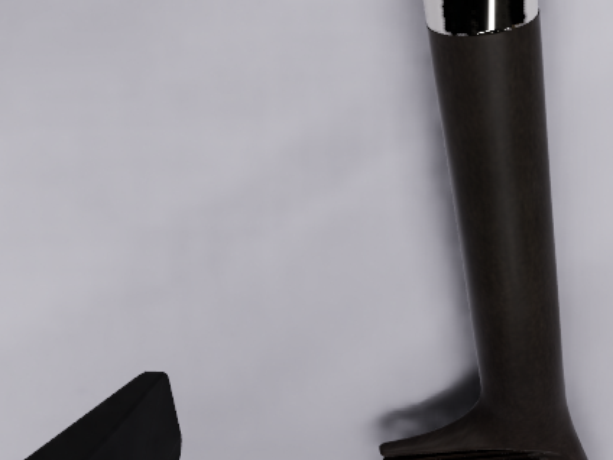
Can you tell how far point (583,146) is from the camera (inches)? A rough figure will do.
6 in

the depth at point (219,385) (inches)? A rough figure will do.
8 in

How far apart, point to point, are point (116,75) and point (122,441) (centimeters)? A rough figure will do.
8 cm

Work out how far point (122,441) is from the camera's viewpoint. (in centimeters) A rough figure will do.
10 cm

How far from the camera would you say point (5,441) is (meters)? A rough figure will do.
0.21 m

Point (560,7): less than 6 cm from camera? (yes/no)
no

